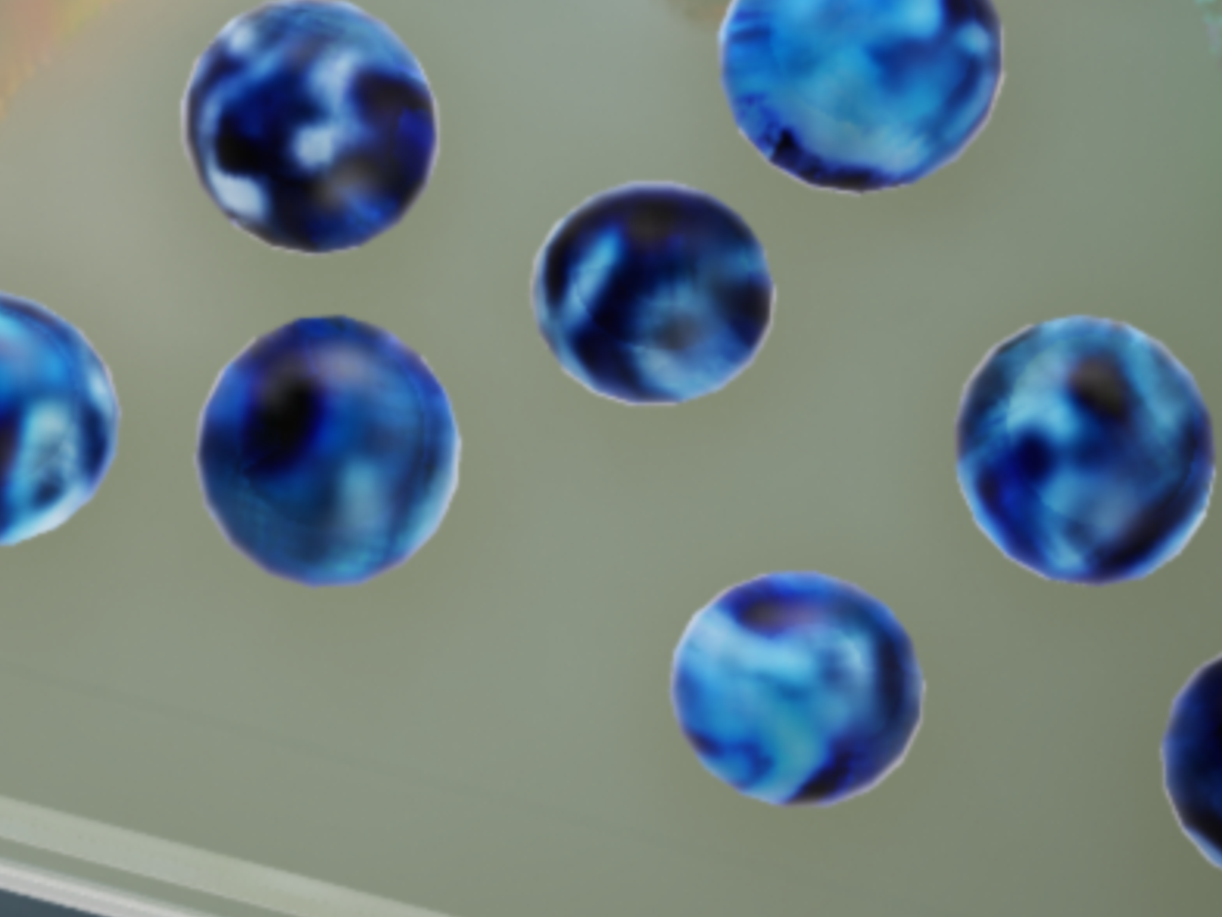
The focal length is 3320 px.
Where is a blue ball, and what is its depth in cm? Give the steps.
Location: (288, 120)
Edge pixels: (224, 28), (398, 224)
Span in the image = √((398 - 224)² + (224 - 28)²) = 262 px
Real span ≈ 2.8 cm
Depth = focal length · real span / span in the image = 3320 · 2.8 / 262 = 35.5 cm
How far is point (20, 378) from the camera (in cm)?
33.9
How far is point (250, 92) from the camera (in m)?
0.350
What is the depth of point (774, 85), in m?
0.355
